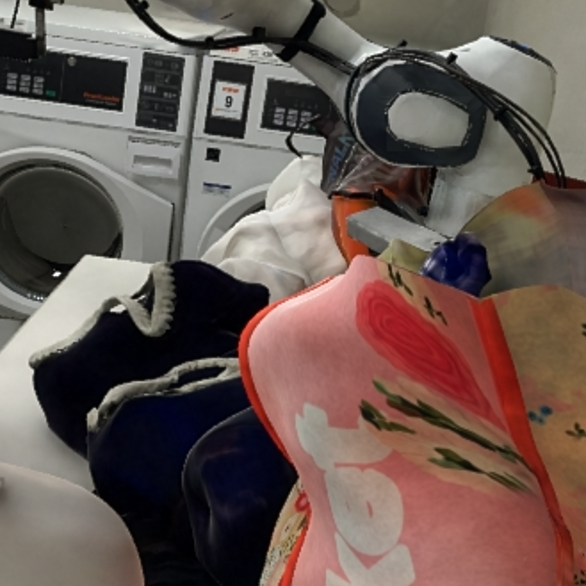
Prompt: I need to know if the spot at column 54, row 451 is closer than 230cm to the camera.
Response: yep

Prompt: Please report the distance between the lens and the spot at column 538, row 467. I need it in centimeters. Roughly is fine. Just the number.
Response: 45

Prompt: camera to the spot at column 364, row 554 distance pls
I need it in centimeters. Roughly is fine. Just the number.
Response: 52

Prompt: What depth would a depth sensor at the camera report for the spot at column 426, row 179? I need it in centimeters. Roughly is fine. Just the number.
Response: 136

